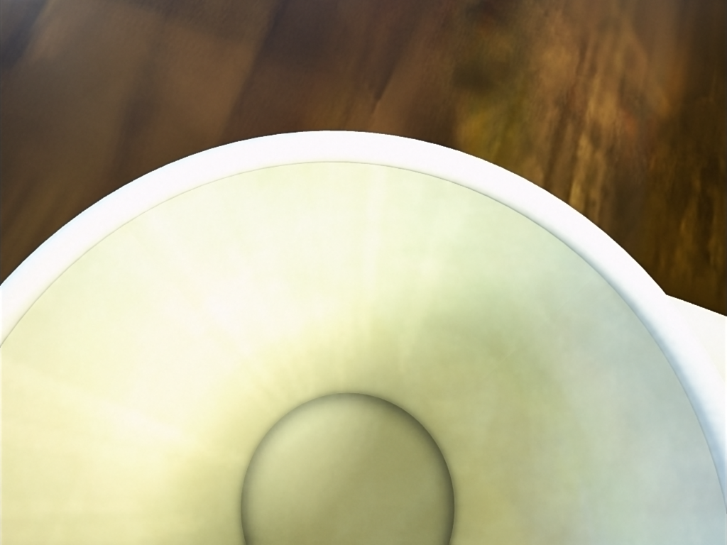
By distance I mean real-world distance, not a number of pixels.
How far do you reckon the spot at (257,93) is from the spot at (143,349)? -> That's roughly 15cm.
Compute the depth of the spot at (50,406) in camera coordinates. -> It's 8cm away.
Depth-wise, the spot at (143,349) or the spot at (713,7): which comes first? -> The spot at (143,349).
The spot at (257,93) and the spot at (272,333): which of them is farther from the lens? -> My answer is the spot at (257,93).
How far is the spot at (378,263) from where the picture was taken? -> It's about 10cm away.
What's the distance to the spot at (39,54) from the camera position? -> It's roughly 22cm from the lens.
